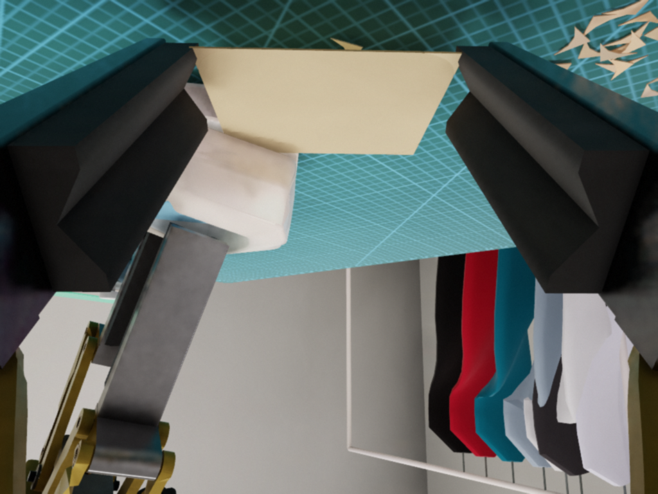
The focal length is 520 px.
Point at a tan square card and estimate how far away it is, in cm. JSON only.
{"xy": [289, 81], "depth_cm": 12.4}
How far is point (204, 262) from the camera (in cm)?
18.8
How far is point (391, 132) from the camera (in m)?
0.153
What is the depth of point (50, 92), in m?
0.075
